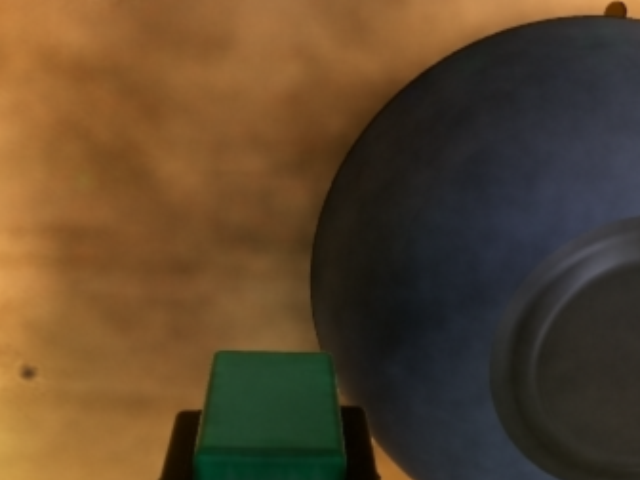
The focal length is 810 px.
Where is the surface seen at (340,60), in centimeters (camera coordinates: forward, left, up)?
(25.2, -0.6, 5.6)

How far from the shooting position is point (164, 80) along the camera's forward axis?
0.252 meters

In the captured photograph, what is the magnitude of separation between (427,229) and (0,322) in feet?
0.504

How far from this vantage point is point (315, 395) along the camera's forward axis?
153 millimetres

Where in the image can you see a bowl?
[606,208]

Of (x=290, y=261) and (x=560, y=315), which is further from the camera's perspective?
(x=290, y=261)

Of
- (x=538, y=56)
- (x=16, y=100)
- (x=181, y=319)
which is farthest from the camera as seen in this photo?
(x=181, y=319)

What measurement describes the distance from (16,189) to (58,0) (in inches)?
2.43

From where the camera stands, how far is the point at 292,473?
0.135 meters

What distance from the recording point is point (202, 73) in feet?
0.827

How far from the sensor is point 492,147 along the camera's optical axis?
0.688 feet

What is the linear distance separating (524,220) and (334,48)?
0.280 ft

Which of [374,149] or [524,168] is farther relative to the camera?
[374,149]

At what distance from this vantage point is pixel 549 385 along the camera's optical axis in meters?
0.213

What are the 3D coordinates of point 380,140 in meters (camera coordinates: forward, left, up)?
(0.243, -0.018, 0.030)

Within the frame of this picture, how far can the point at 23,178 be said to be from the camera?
0.260 meters

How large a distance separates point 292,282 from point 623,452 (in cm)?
11.4

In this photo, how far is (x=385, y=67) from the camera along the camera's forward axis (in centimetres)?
25.4
